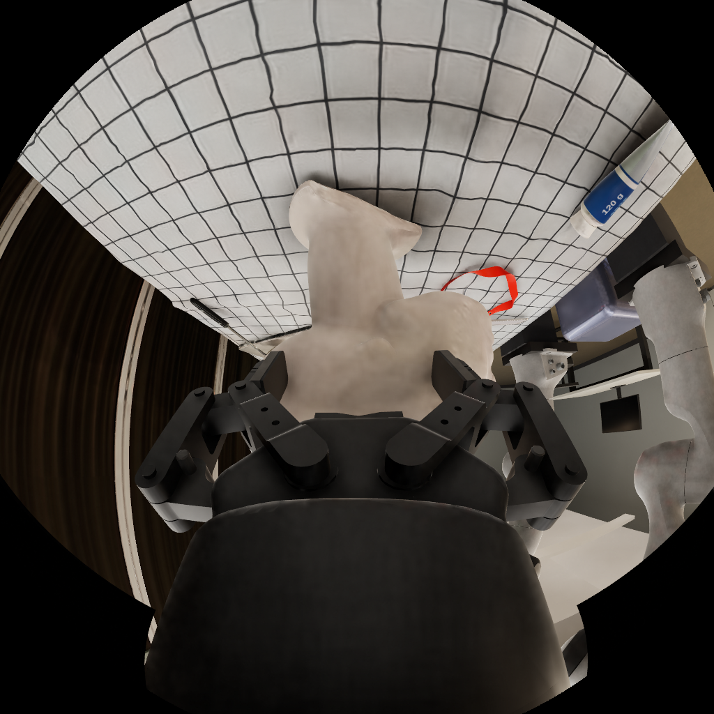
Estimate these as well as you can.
Let me check the distance from the red lanyard at 489,271 to the spot at pixel 130,553. Use millimetres. Leave out the unit. -> 1034
farther from camera: the red lanyard at 489,271 than the spot at pixel 215,102? (Y/N) -> Y
The spot at pixel 215,102 and the spot at pixel 447,197: distance, in millimetres? Leave out the unit. -> 223
Depth estimate for the spot at pixel 105,267, please. Use millimetres. Leave out the unit. -> 467
